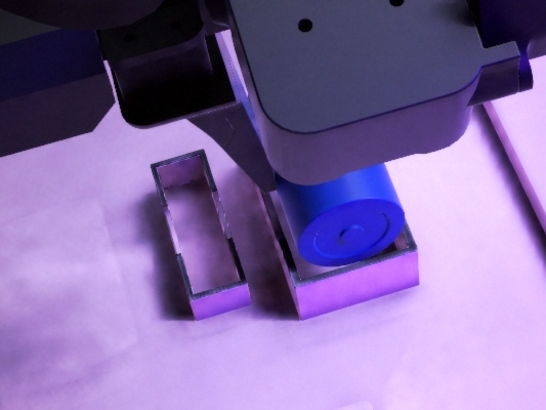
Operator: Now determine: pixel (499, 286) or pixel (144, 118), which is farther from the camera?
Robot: pixel (499, 286)
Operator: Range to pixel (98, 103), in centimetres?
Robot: 33.7
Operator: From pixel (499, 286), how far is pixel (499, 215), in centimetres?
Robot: 2.6
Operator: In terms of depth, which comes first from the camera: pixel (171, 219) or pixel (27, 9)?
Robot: pixel (27, 9)
